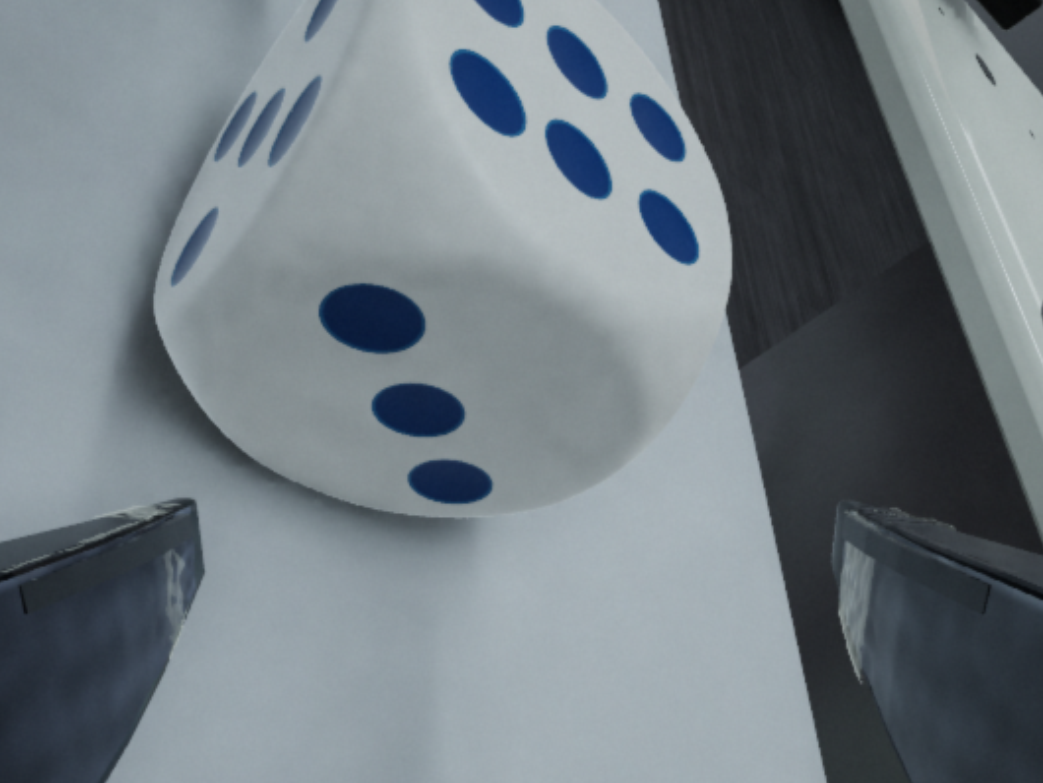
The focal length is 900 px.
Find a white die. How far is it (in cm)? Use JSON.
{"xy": [483, 339], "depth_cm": 13.9}
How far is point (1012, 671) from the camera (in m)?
0.079
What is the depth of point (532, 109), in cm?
14.0
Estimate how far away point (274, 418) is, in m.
0.158
